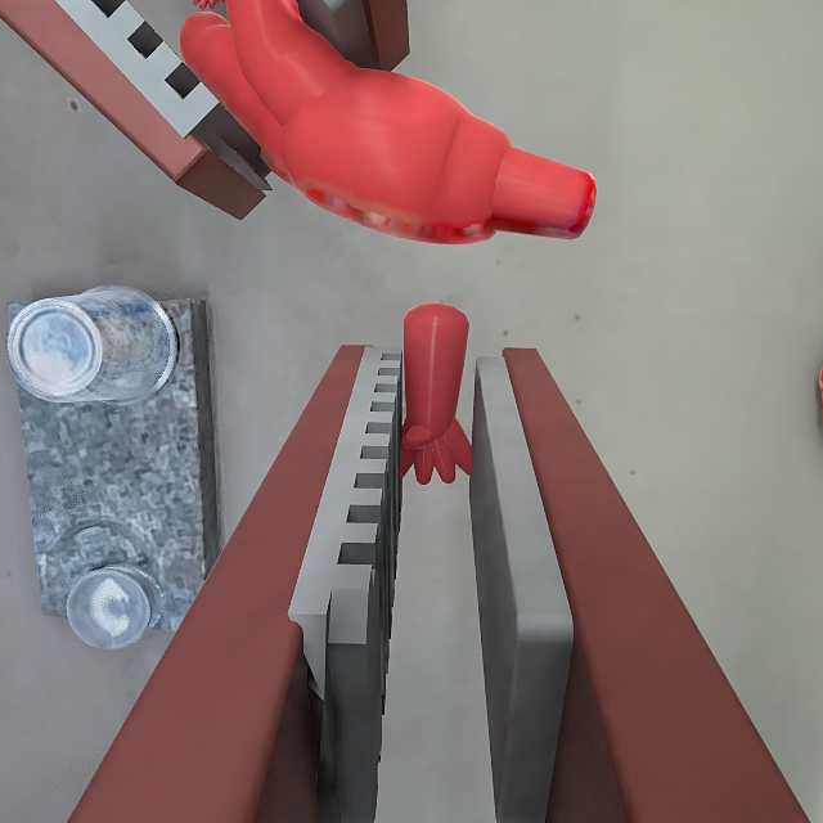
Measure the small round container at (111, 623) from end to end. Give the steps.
Real size ≈ 2.8 cm
Opposite edges: (66, 608), (153, 608)
Apparent size = 153 - 66 = 87 px
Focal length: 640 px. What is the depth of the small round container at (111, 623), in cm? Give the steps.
Distance from the camera = focal length · real size / apparent size = 640 · 2.8 / 87 = 20.6 cm
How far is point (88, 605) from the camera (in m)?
0.21
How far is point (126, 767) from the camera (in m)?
0.03
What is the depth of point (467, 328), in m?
0.07
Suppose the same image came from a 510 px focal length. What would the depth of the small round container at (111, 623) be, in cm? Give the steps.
Distance from the camera = focal length · real size / apparent size = 510 · 2.8 / 87 = 16.4 cm
